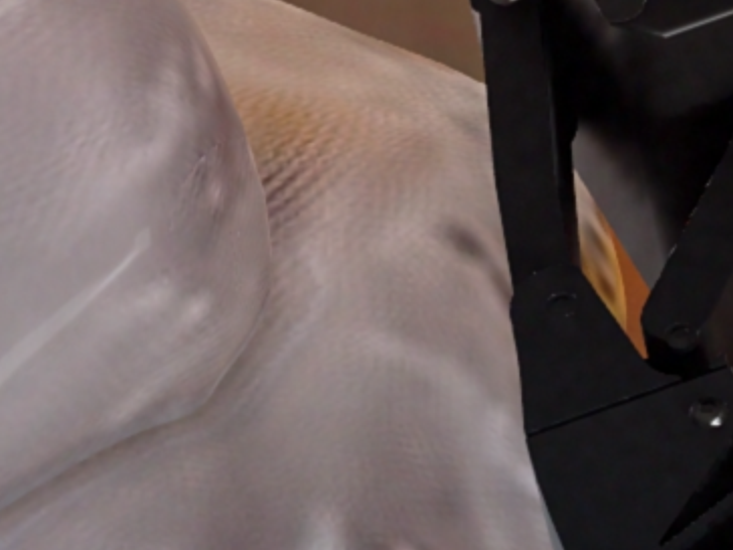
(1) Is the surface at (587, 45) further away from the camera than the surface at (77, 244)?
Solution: No
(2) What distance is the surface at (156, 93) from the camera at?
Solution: 88 cm
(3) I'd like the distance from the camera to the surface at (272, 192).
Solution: 93 cm
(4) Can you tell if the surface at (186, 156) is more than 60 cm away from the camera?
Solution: Yes
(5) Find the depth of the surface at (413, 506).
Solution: 89 cm
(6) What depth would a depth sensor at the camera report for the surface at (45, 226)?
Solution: 87 cm
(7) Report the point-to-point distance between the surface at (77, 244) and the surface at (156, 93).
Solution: 3 cm
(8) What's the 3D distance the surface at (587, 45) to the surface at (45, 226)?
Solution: 32 cm
